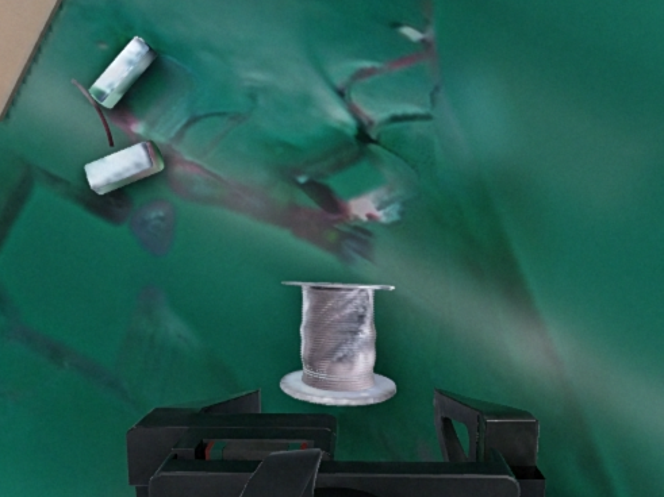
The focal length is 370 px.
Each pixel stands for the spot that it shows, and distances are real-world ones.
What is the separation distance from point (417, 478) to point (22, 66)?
35.3 centimetres

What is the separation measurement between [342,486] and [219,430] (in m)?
0.04

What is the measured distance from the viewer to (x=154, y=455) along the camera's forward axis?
124 millimetres

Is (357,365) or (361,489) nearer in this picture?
(361,489)

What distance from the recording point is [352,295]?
0.20 metres

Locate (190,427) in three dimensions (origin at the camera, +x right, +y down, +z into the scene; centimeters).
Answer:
(-4.5, 5.7, 12.3)

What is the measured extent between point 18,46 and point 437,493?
370 millimetres

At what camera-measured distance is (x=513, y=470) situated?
12.5 cm

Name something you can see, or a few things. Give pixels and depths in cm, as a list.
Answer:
- white green battery (133, 56): 25.2 cm

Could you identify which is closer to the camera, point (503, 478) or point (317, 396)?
point (503, 478)

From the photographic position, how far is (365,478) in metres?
0.10

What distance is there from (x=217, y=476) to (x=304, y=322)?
4.38 inches

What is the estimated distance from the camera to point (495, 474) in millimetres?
97

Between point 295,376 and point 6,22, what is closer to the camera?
point 295,376

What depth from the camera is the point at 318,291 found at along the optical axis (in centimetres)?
20.2

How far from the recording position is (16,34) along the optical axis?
10.93 inches

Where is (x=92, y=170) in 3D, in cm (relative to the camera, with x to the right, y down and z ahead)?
(-15.2, -5.0, 24.8)

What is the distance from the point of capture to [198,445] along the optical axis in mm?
113
